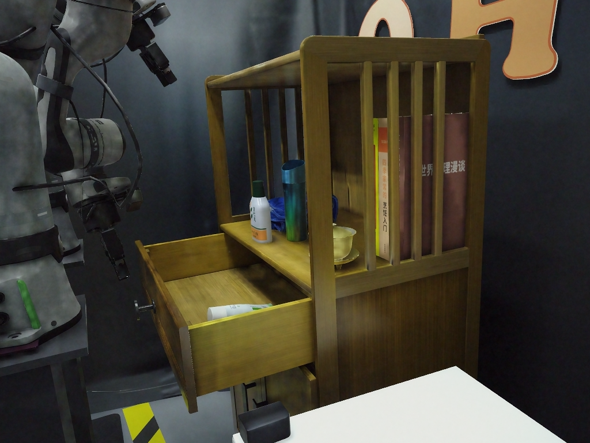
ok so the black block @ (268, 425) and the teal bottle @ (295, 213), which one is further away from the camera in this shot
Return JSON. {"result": "teal bottle"}
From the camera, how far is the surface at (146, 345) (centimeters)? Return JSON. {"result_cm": 194.9}
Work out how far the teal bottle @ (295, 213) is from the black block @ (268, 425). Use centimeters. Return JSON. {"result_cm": 55.3}
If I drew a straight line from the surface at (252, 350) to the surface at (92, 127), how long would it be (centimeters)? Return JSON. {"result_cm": 52.4}
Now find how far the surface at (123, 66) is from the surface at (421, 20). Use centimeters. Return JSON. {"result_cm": 110.8}
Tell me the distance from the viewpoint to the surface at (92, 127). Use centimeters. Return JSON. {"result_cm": 87.9}
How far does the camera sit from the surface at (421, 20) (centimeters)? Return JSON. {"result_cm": 146.1}
